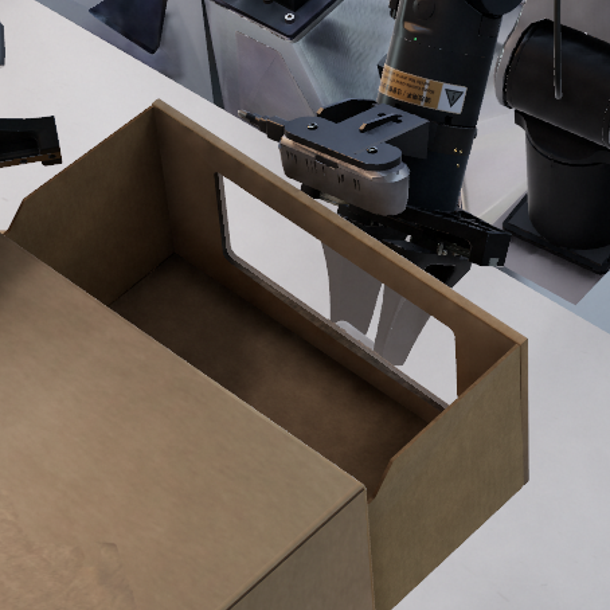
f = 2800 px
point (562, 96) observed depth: 1.7 m
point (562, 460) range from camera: 1.7 m
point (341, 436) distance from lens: 1.5 m
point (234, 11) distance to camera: 2.0 m
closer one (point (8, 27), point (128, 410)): point (128, 410)
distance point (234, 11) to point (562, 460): 0.5 m
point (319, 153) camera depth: 1.5 m
